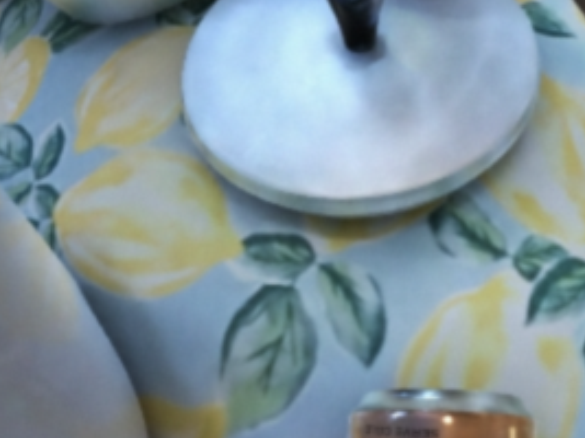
Checking: how far is the round grey lid at pixel (397, 84) from my camera right now?
A. 0.10 m
B. 0.21 m
B
Give me the range from the camera to point (134, 395).
A. 0.38 m
B. 0.11 m
C. 0.20 m
C
Looking at this photo, what's the depth of point (415, 226)?
A. 0.11 m
B. 0.21 m
C. 0.40 m
B
I'm wondering how far the round grey lid at pixel (397, 84) is from point (415, 226).
A. 0.12 m
B. 0.06 m
B
How much distance separates the camera from point (117, 206)?
A. 0.80 m
B. 0.44 m
C. 0.24 m
C
Can you tell if point (316, 421) is more than 0.3 m away from the camera?
A. No
B. Yes
A
